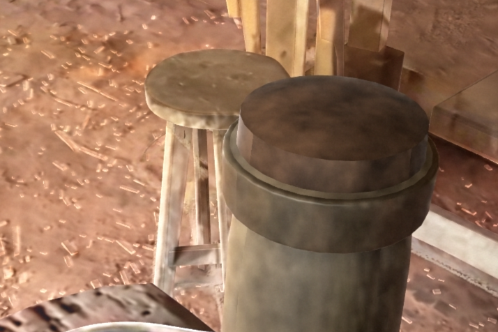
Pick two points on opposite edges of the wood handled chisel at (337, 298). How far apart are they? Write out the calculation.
Real span ≈ 2.4 cm
Opposite edges: (224, 296), (404, 300)
Span in pixels = √((404 - 224)² + (300 - 296)²) = 180 px
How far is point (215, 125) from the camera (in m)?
0.99
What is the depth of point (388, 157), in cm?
7.2
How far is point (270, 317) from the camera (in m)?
0.09
